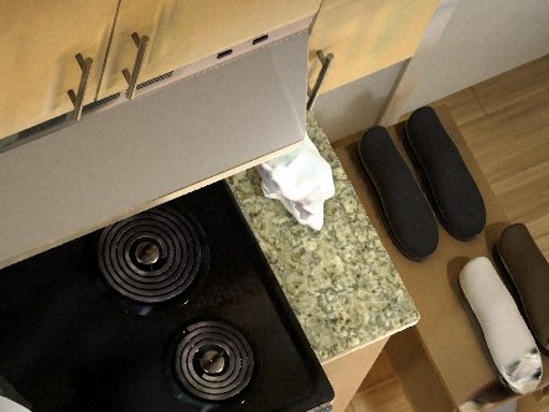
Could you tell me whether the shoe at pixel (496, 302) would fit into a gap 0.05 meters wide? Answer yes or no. No
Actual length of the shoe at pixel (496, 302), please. 0.28 meters
